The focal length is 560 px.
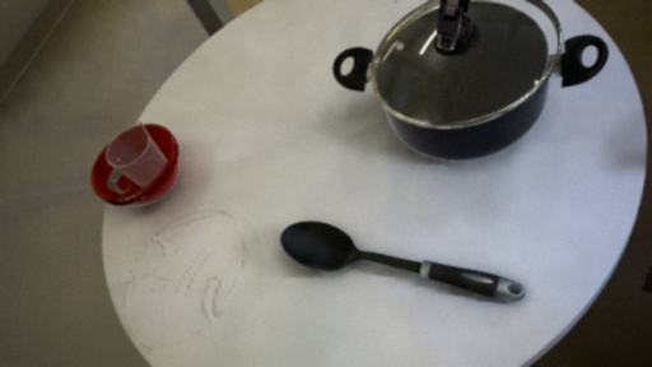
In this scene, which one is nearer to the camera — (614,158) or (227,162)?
(614,158)

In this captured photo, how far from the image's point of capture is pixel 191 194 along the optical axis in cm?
98.0

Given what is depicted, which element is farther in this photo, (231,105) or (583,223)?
(231,105)

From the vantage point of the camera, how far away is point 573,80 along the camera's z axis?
2.368 feet

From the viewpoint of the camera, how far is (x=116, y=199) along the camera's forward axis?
3.055 ft

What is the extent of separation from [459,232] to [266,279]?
0.951 ft

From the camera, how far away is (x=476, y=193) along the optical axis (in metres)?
0.797

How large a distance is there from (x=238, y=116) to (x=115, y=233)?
305 mm

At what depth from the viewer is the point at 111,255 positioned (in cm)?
96.5

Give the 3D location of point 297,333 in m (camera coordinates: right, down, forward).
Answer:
(-0.040, 0.207, 0.773)

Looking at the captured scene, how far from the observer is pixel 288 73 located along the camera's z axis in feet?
3.496

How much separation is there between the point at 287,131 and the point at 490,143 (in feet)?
1.208

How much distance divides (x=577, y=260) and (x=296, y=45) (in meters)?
0.662

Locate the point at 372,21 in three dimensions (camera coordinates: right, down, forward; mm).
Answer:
(89, -310, 1066)

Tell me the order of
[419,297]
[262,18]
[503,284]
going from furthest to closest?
[262,18] > [419,297] > [503,284]

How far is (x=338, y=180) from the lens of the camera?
0.890 meters

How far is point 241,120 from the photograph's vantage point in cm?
103.9
